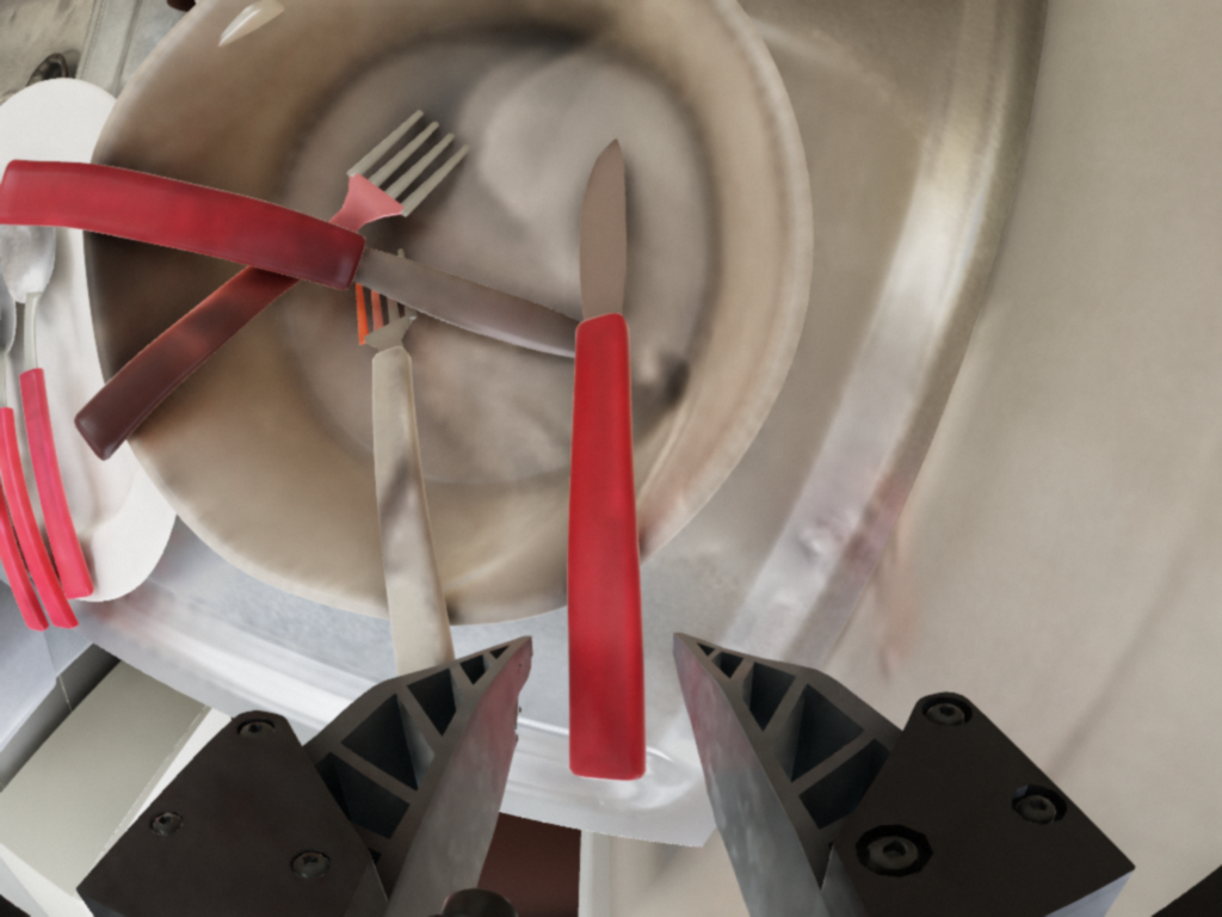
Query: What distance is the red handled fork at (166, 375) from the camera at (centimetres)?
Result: Roughly 11.5 cm
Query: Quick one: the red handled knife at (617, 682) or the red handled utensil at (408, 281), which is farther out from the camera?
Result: The red handled utensil
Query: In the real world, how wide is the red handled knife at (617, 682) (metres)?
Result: Roughly 0.014 m
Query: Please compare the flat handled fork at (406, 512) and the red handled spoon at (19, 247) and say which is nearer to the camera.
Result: The flat handled fork
